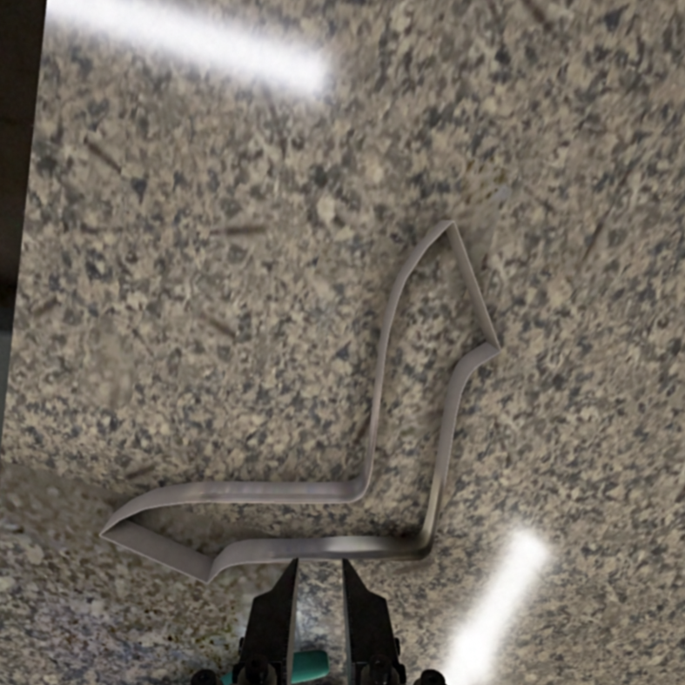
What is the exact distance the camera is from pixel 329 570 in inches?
10.78

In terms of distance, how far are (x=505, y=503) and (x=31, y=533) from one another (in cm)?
29.2

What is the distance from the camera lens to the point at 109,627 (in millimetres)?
277

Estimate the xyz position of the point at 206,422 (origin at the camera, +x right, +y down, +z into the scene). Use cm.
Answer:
(-7.7, 4.6, 24.2)

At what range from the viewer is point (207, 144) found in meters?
0.206

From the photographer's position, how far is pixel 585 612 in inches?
11.57

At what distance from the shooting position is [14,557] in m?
0.258

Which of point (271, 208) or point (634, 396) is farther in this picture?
point (634, 396)

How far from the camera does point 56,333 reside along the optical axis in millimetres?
224

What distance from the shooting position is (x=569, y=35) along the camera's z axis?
0.205 metres

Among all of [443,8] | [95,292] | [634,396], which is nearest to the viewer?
[443,8]

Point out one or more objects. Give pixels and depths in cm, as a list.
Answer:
- bent metal strip (296, 493): 24.3 cm

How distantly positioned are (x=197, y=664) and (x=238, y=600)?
0.066m

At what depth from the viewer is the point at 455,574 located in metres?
0.280

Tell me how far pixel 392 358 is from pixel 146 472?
15.8 centimetres

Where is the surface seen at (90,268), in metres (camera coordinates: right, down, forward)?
(-0.126, -0.037, 0.217)

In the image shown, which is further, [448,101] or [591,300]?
[591,300]

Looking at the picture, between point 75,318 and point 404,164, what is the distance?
18.2 cm
